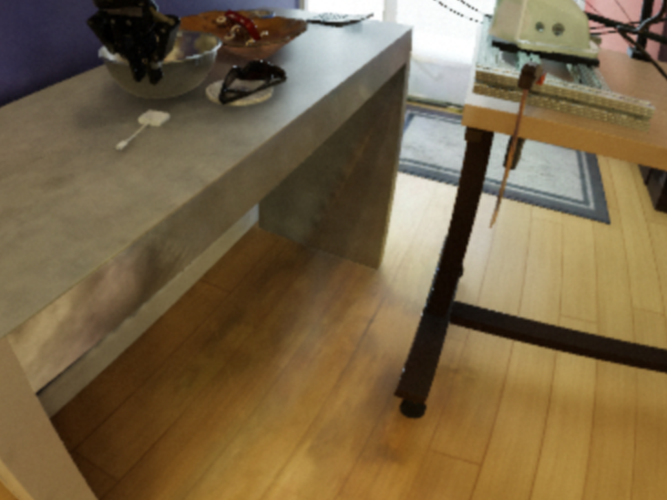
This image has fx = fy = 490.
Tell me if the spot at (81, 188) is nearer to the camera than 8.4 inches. No.
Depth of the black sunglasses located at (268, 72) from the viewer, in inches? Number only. 29.2
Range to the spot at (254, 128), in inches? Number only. 24.7
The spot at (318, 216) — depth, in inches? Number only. 61.5
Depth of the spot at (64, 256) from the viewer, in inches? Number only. 15.7
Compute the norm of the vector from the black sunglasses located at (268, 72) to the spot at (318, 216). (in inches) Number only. 33.1
